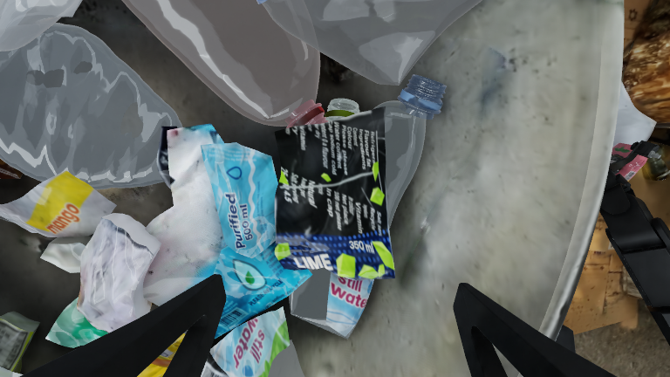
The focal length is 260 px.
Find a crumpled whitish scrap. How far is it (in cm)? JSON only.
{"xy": [123, 243], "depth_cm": 17.0}
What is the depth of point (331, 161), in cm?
17.6
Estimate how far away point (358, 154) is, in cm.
18.1
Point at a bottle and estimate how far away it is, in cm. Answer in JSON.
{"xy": [413, 104], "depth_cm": 18.0}
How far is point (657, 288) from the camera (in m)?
0.482
